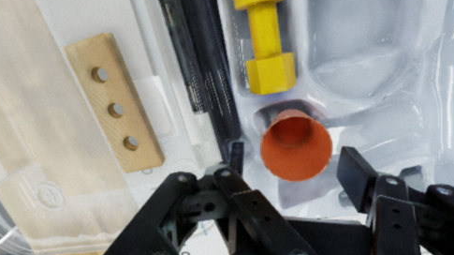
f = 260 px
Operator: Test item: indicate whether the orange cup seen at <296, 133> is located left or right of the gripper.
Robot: right
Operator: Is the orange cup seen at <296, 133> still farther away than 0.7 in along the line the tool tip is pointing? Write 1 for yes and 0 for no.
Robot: 1
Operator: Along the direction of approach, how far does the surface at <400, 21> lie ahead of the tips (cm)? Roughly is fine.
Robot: approx. 3 cm
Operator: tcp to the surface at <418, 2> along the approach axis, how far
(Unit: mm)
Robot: approx. 12 mm
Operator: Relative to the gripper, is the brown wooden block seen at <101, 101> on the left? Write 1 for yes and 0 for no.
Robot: 1
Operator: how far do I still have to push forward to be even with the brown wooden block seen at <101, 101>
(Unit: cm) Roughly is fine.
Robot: approx. 4 cm
